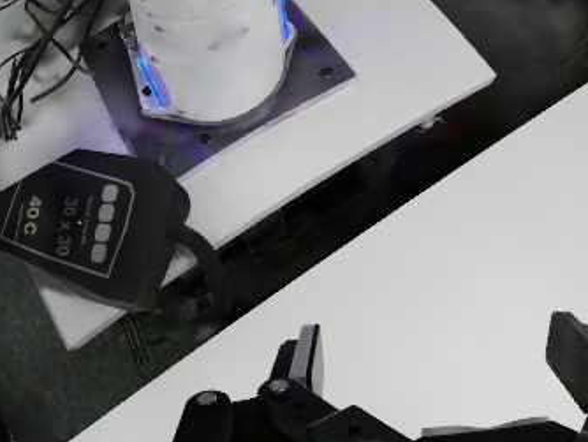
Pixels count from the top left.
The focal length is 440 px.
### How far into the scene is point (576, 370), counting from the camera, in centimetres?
11.4 cm

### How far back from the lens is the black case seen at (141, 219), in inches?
14.8 in

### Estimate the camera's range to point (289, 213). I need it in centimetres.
112.5 cm

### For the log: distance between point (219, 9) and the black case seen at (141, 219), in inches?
7.4 in

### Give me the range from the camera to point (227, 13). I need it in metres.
0.317 m

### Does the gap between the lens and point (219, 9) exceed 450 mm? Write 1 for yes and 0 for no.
0

